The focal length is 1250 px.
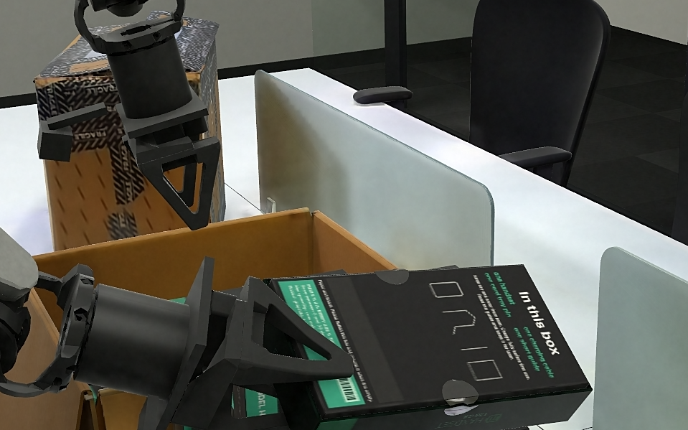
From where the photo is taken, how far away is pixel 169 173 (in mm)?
2009

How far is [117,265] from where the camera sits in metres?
1.775

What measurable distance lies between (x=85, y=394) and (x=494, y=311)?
0.664m

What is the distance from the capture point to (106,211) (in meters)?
2.028

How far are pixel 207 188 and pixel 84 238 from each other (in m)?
1.076

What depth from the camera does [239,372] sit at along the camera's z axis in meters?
0.693

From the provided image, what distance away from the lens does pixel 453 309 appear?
2.656 feet

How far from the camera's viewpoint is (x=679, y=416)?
1.345 m

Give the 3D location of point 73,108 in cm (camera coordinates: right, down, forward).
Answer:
(-42.6, -16.8, 197.0)

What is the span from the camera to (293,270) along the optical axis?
1891 millimetres

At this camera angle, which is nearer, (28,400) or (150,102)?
(150,102)

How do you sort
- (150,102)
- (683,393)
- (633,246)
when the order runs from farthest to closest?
(633,246) → (683,393) → (150,102)

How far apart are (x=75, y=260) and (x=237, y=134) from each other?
51.98 inches

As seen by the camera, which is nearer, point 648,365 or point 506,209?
point 648,365

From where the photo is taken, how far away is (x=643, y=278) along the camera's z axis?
1362mm

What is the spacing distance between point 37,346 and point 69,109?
56.3 centimetres

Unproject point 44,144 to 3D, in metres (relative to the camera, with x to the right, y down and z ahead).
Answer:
(-0.238, -0.056, 0.995)

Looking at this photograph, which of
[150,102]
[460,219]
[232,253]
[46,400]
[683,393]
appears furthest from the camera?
[232,253]

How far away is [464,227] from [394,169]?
0.685 ft

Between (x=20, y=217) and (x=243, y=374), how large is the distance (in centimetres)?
190.9

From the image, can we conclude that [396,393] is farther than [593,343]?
No

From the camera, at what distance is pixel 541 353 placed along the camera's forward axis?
31.88 inches

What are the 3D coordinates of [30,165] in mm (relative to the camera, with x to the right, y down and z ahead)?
(-712, -112, 2842)
